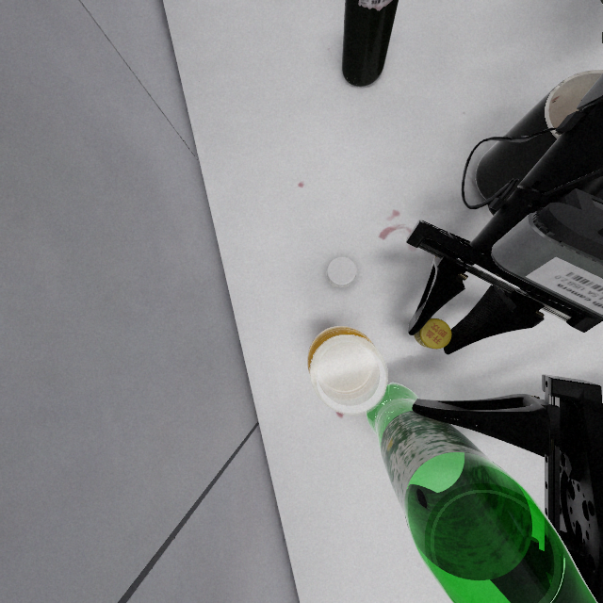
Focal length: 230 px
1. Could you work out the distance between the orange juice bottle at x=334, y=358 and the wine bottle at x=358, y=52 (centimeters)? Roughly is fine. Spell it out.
Thirty-nine centimetres
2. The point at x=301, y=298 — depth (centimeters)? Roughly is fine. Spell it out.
Thirty centimetres
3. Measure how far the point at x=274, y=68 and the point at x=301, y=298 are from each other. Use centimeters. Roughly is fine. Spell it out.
Thirty-seven centimetres
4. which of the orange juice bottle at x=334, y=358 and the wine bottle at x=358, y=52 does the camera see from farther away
The wine bottle
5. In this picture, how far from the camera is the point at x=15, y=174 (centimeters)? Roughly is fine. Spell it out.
Eleven centimetres
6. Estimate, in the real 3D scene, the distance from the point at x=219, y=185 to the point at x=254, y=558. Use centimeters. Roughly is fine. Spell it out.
Forty-four centimetres
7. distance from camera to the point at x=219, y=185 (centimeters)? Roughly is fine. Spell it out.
Thirty-four centimetres
